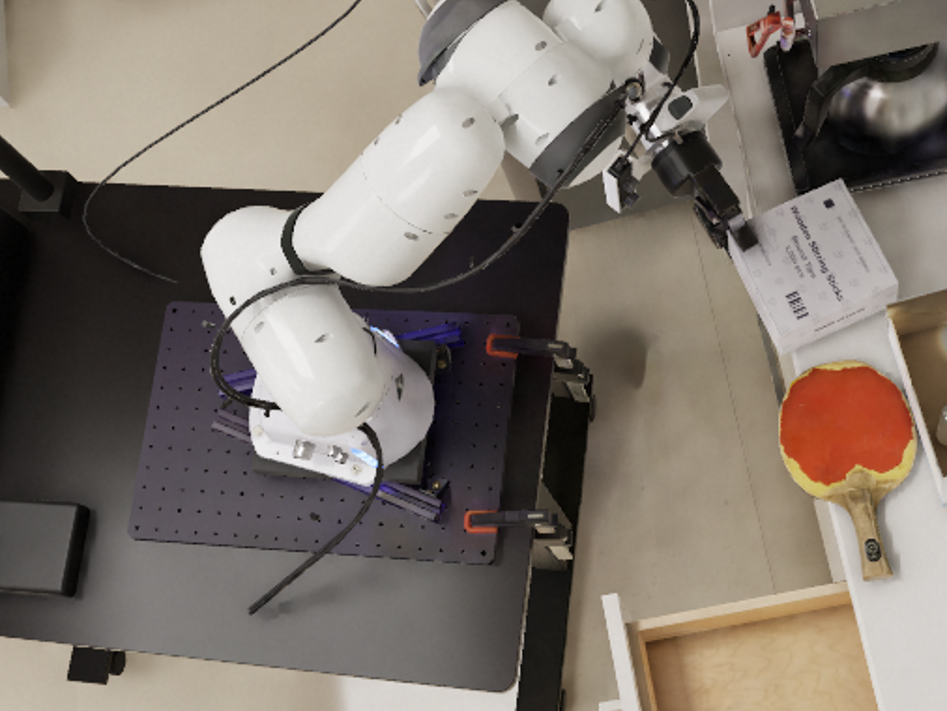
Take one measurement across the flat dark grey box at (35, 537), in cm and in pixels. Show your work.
Actual size ≈ 11.5 cm
Endpoints: (25, 594), (43, 499)
Size in pixels = √((43 − 25)² + (594 − 499)²) = 97 px
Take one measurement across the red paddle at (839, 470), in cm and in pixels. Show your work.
Actual size ≈ 13.5 cm
Endpoints: (788, 470), (911, 470)
Size in pixels = 911 − 788 = 123 px
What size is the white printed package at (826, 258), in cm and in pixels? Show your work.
Actual size ≈ 15.6 cm
Endpoints: (750, 297), (873, 235)
Size in pixels = √((873 − 750)² + (297 − 235)²) = 138 px
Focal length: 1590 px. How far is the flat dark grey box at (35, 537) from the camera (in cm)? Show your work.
Depth = focal length × actual size / size in pixels = 1590 × 11.5 / 97 = 188.5 cm
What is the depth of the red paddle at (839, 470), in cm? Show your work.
Depth = focal length × actual size / size in pixels = 1590 × 13.5 / 123 = 174.5 cm
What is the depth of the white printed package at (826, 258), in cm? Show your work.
Depth = focal length × actual size / size in pixels = 1590 × 15.6 / 138 = 179.7 cm
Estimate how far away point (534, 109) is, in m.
1.44
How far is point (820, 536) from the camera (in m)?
2.64
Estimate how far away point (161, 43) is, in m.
3.22
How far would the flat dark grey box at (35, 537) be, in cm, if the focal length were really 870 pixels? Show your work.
Depth = focal length × actual size / size in pixels = 870 × 11.5 / 97 = 103.1 cm
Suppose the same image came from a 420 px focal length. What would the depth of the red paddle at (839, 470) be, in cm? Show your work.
Depth = focal length × actual size / size in pixels = 420 × 13.5 / 123 = 46.1 cm
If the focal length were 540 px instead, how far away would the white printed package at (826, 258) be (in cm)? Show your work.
Depth = focal length × actual size / size in pixels = 540 × 15.6 / 138 = 61.0 cm
